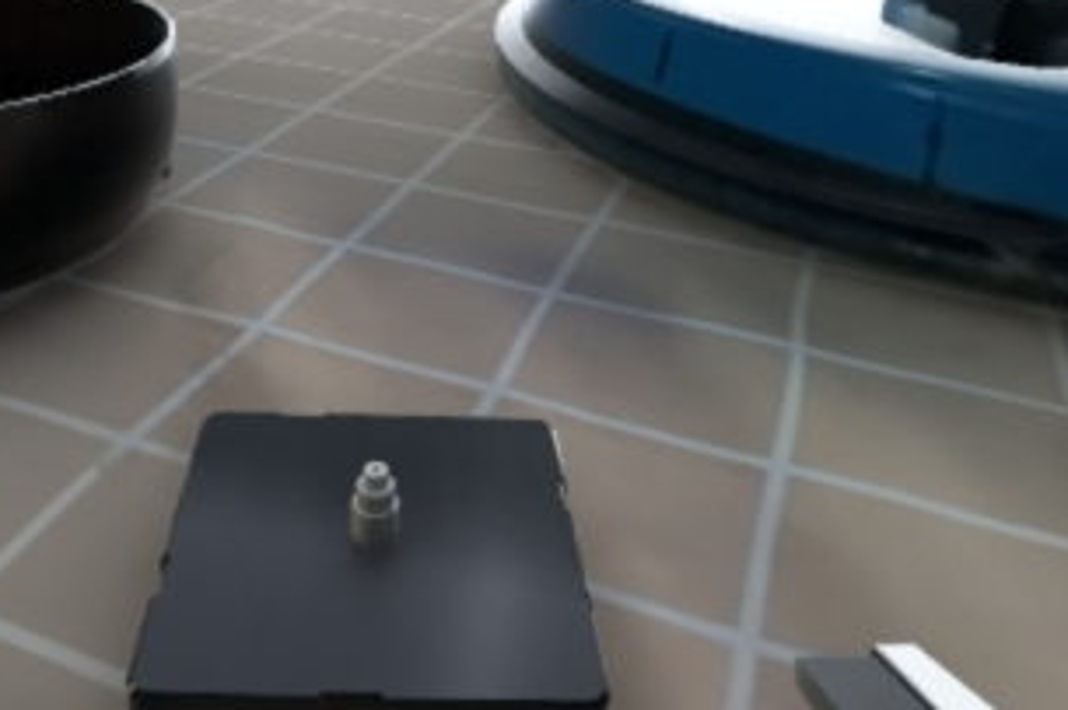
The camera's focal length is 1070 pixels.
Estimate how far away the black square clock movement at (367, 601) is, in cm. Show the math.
True size ≈ 5.5 cm
Endpoints: (151, 597), (591, 607)
Size in pixels = √((591 - 151)² + (607 - 597)²) = 440 px
Depth = focal length · true size / size in pixels = 1070 · 5.5 / 440 = 13.4 cm
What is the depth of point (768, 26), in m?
0.274
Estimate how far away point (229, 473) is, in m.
0.157
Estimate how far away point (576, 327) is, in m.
0.229
